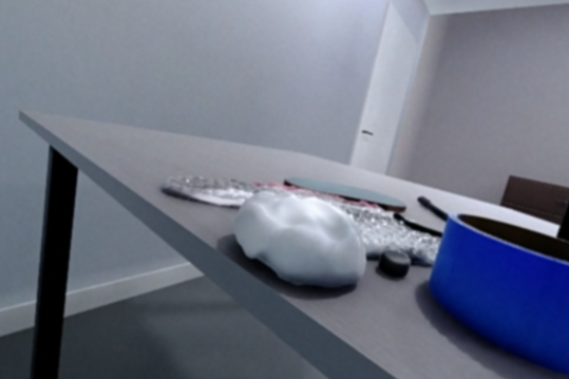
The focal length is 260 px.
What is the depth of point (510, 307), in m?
0.110
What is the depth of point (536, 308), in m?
0.105
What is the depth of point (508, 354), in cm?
10.9
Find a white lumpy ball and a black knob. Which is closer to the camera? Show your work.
White lumpy ball: pixel (320, 252), depth ~ 11.8 cm
Black knob: pixel (401, 261), depth ~ 15.6 cm
Compare the depths: 11.8 < 15.6
Closer to the camera: white lumpy ball
